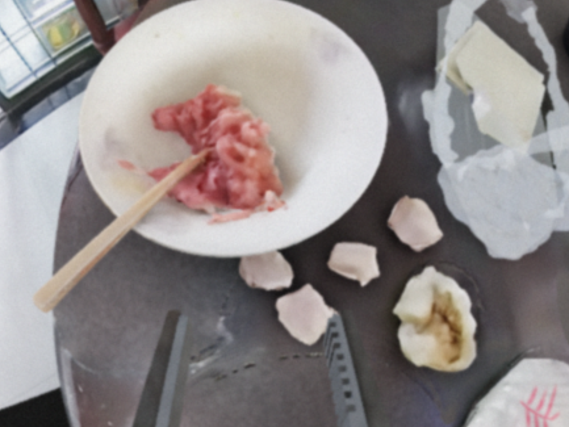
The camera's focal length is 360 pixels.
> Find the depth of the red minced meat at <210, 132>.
About 0.215 m from the camera.
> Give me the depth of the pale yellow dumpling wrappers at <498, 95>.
0.251 m or so.
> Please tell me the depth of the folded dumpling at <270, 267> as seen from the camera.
0.202 m from the camera.
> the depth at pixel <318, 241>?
Estimated at 0.226 m.
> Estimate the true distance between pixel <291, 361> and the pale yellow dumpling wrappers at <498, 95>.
Just about 0.257 m.
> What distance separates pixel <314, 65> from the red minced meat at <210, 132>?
roughly 0.082 m
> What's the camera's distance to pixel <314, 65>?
Depth: 0.224 m.
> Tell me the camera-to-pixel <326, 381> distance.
0.201 m.
